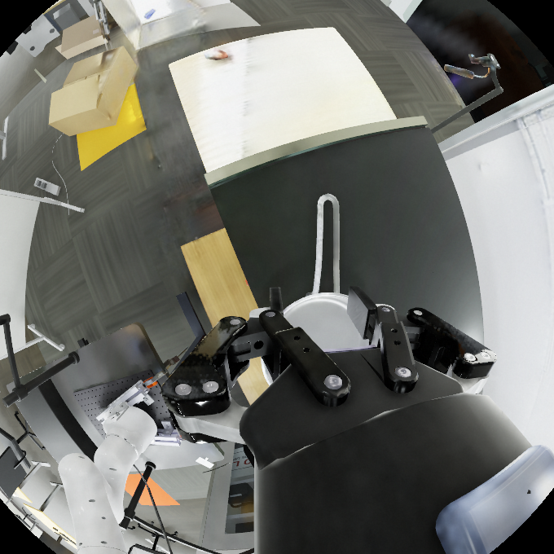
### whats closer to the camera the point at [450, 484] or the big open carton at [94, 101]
Comparing the point at [450, 484] and the big open carton at [94, 101], the smaller distance from the camera belongs to the point at [450, 484].

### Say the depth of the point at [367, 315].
From the viewpoint of this photo, the point at [367, 315] is 13.2 centimetres away.

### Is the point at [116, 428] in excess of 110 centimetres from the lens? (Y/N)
N

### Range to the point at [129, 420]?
The camera sees the point at [129, 420] at a depth of 55.3 centimetres.

